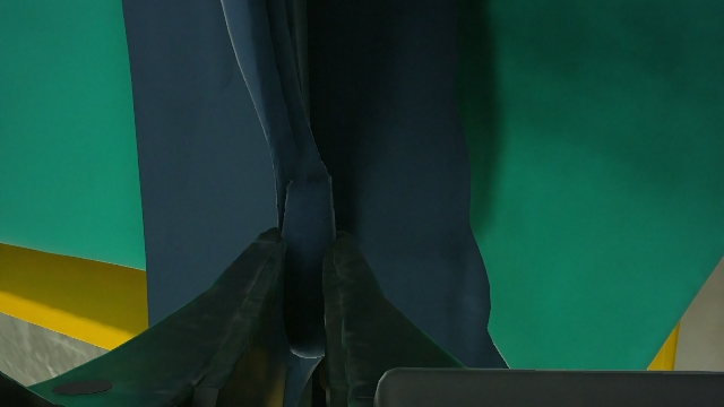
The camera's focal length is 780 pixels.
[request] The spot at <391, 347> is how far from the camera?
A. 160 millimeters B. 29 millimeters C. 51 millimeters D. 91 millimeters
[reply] D
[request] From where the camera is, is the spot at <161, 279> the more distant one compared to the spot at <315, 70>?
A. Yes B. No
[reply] A
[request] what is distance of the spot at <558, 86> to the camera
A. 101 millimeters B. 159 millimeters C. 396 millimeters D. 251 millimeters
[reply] B
